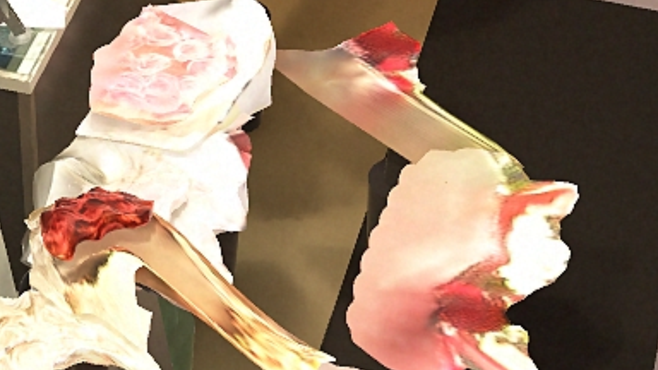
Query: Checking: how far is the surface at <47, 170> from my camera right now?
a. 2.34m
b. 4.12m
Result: b.
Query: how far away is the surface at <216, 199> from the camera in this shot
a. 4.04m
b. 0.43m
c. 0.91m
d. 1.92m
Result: a.
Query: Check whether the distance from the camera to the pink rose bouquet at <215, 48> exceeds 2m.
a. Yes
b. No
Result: a.
